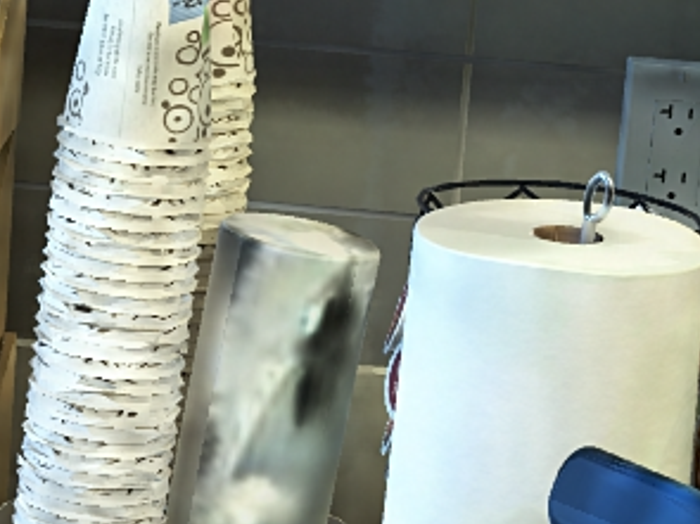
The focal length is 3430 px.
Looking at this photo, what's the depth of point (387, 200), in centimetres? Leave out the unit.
216
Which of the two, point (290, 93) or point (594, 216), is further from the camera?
point (290, 93)
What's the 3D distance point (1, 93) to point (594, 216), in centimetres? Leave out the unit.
48
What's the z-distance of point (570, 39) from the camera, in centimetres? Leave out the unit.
213
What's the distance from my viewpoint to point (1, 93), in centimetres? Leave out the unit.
197
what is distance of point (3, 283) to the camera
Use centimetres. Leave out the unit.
208
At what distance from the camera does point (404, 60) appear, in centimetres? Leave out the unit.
214
